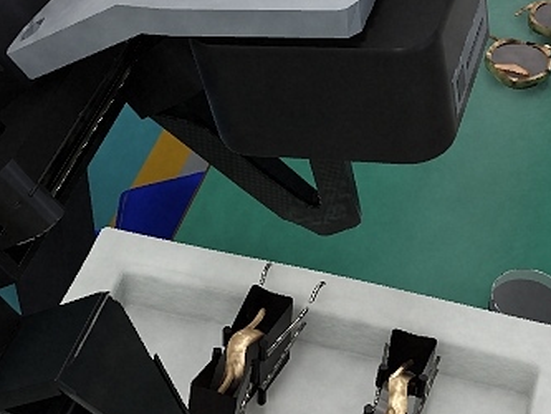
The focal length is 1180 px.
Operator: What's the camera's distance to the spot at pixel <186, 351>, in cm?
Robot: 55.7 centimetres
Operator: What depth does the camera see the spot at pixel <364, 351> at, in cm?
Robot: 55.3 centimetres
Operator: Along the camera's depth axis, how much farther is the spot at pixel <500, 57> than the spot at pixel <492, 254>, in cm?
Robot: 11.1 centimetres
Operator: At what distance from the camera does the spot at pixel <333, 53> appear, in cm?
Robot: 18.1 centimetres
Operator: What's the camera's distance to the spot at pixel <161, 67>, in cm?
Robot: 23.8 centimetres
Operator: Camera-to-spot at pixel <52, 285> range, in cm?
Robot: 77.8 centimetres
